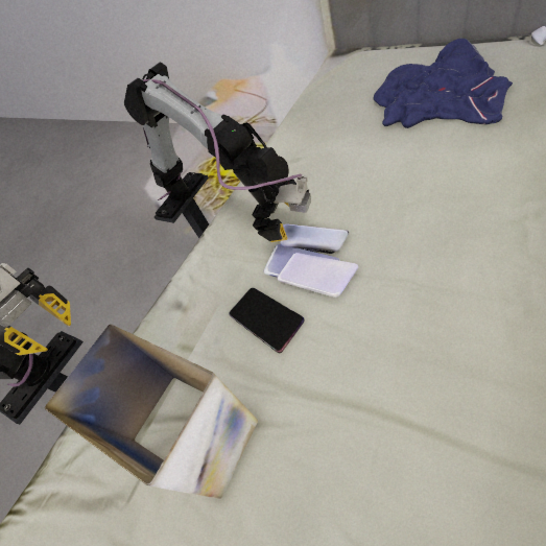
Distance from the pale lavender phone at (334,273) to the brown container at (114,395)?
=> 20 inches
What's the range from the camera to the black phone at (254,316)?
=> Estimated at 32 inches.
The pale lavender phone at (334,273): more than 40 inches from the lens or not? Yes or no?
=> no
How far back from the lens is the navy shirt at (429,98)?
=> Somewhere near 42 inches.
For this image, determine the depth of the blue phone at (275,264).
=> Approximately 35 inches.
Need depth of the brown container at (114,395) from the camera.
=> About 27 inches from the camera.
